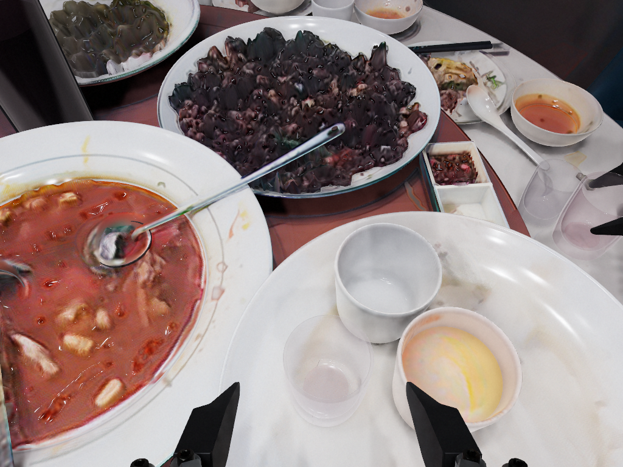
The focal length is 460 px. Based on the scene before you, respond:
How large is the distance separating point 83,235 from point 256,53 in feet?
1.18

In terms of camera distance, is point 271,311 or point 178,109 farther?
point 178,109

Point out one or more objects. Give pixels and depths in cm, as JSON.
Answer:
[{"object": "white bowl", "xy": [546, 119], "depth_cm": 67.0}, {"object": "small glass", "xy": [325, 351], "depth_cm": 33.0}]

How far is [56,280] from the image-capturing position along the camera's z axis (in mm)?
417

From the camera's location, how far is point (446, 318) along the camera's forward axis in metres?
0.30

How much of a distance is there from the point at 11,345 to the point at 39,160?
0.20m

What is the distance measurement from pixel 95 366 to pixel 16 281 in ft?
0.40

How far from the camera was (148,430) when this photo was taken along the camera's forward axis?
0.32 meters

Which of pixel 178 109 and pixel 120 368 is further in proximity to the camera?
pixel 178 109

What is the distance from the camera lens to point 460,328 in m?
0.31

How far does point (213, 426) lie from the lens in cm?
16.3

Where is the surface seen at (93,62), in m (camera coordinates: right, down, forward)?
(-0.313, -0.245, 0.663)

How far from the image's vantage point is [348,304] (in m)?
0.31

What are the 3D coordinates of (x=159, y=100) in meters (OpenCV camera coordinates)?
(-0.188, -0.165, 0.571)

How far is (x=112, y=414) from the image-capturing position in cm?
35.1

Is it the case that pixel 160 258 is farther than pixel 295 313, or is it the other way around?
pixel 160 258

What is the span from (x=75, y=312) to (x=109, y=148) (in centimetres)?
18.2

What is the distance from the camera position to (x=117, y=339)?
15.10 inches
